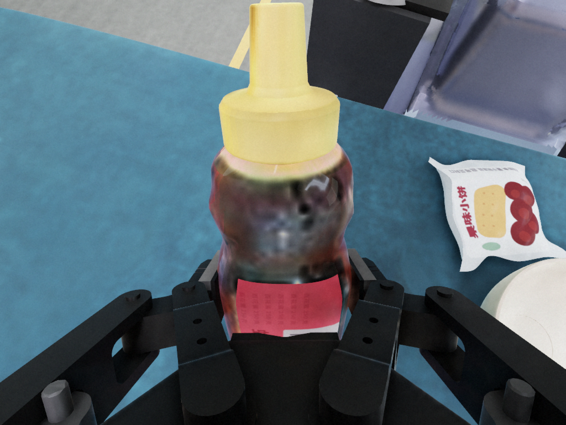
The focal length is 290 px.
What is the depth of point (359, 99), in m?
0.484
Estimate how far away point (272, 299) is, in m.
0.114
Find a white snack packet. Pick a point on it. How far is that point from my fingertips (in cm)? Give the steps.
Where the fingertips would meet: at (286, 268), depth: about 15.3 cm
White snack packet: at (479, 203), depth: about 24.4 cm
Forward = object depth - fingertip depth = 24.4 - 15.3 = 9.1 cm
Right of the fingertips: about 16.1 cm
Down from the fingertips: about -3.7 cm
Total distance = sqrt(forward^2 + right^2 + down^2) = sqrt(9.1^2 + 16.1^2 + (-3.7)^2) = 18.9 cm
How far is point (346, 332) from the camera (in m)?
0.076
